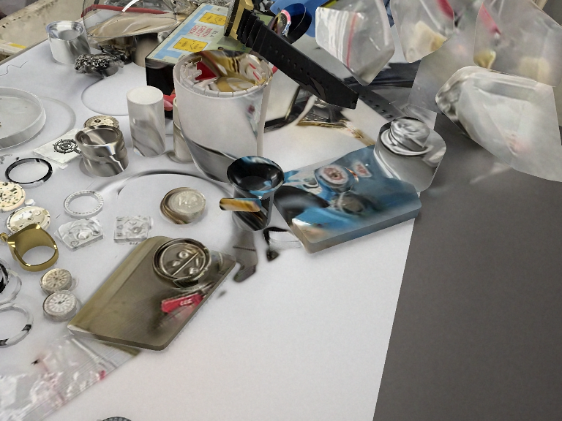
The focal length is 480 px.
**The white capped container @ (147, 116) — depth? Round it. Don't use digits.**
fourteen inches

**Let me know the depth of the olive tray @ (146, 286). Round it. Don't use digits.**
eleven inches

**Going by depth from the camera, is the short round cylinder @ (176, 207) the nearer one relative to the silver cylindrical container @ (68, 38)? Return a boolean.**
true

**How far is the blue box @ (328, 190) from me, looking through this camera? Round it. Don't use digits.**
fourteen inches

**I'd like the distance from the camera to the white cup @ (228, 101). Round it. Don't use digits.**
twelve inches

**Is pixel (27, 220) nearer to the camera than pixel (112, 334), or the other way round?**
pixel (112, 334)

